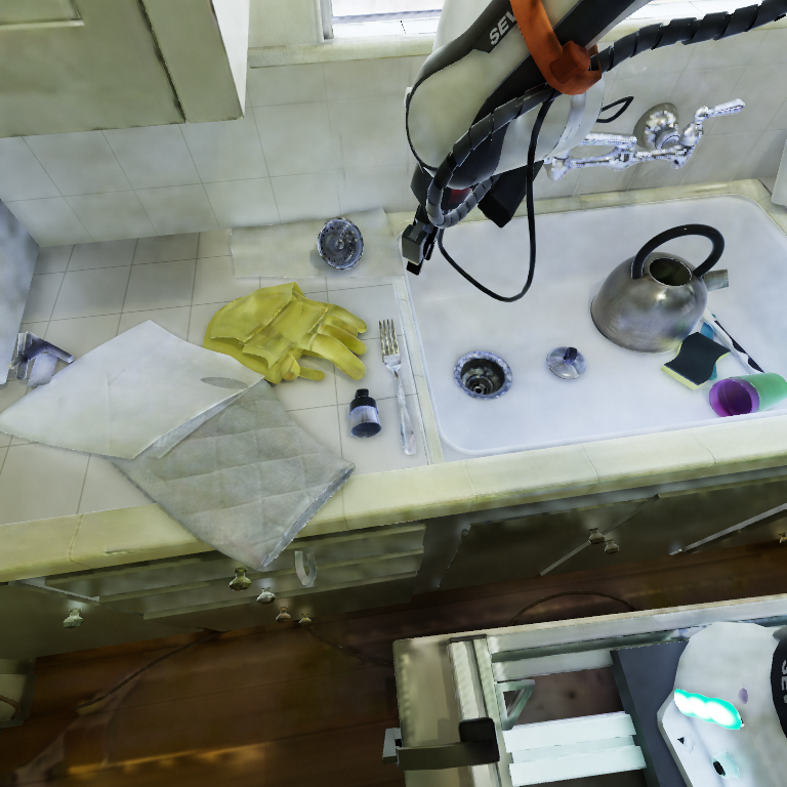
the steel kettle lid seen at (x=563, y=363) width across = 74 mm.
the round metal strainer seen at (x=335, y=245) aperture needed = 77 mm.
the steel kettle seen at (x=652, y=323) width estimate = 170 mm.
